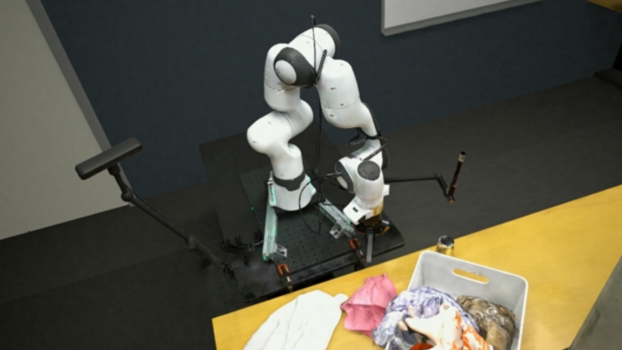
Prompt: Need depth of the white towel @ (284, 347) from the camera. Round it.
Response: 122 cm

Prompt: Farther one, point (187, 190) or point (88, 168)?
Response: Point (187, 190)

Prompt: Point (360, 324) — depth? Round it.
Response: 126 cm

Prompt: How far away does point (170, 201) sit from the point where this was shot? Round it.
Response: 293 cm

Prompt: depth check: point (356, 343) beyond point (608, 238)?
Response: No

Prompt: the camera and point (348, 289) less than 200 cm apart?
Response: Yes

